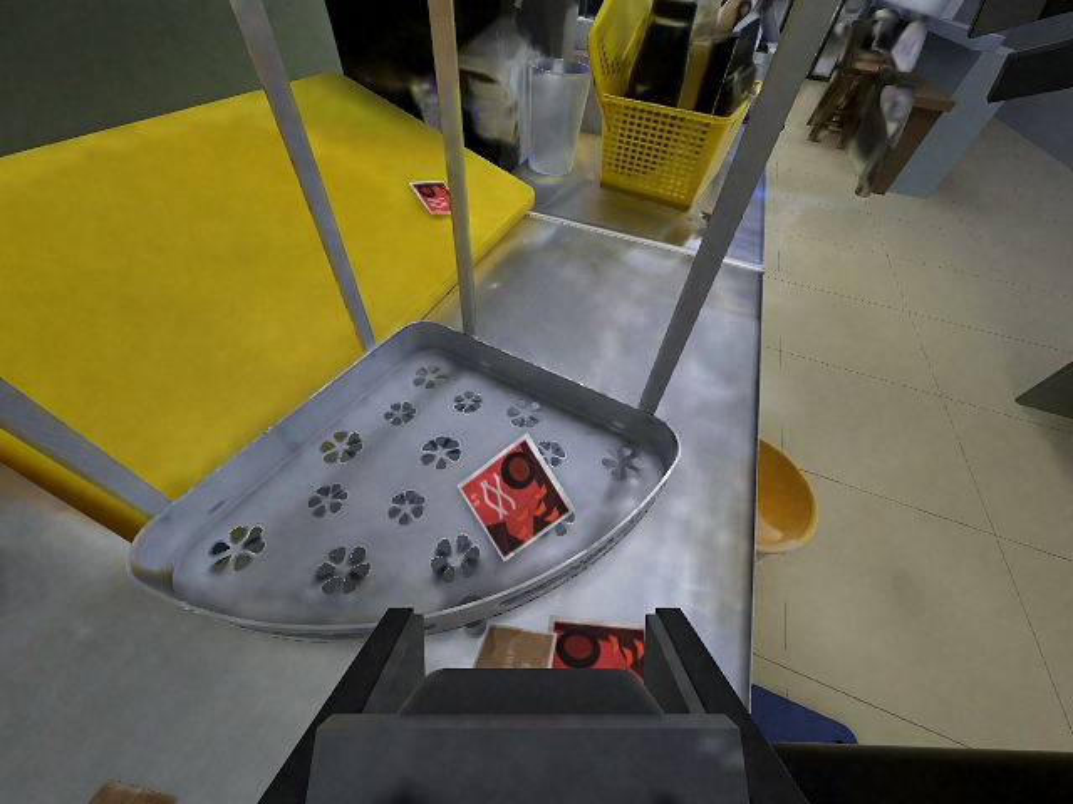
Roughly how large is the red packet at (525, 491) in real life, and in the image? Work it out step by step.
True size ≈ 5.7 cm
Edges: (478, 520), (553, 474)
Apparent size = √((553 − 478)² + (520 − 474)²) = 88 px
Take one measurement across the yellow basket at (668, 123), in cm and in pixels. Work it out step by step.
True size ≈ 21.6 cm
Edges: (598, 106), (749, 106)
Apparent size = 749 − 598 = 151 px
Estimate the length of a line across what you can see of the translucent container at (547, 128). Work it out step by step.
True size ≈ 8.8 cm
Edges: (528, 117), (581, 117)
Apparent size = 581 − 528 = 53 px
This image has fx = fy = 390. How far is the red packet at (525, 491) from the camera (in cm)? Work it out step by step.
Depth = focal length × true size / apparent size = 390 × 5.7 / 88 = 25.3 cm
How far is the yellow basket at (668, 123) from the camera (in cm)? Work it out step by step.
Depth = focal length × true size / apparent size = 390 × 21.6 / 151 = 55.8 cm
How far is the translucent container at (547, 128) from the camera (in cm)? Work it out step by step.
Depth = focal length × true size / apparent size = 390 × 8.8 / 53 = 64.8 cm
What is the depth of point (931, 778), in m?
0.370
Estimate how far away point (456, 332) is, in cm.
31.2
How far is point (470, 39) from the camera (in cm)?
52.3
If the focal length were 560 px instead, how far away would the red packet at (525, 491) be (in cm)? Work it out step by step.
Depth = focal length × true size / apparent size = 560 × 5.7 / 88 = 36.3 cm
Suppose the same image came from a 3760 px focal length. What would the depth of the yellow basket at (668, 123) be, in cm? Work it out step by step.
Depth = focal length × true size / apparent size = 3760 × 21.6 / 151 = 537.9 cm
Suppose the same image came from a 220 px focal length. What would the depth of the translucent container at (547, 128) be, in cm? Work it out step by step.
Depth = focal length × true size / apparent size = 220 × 8.8 / 53 = 36.5 cm
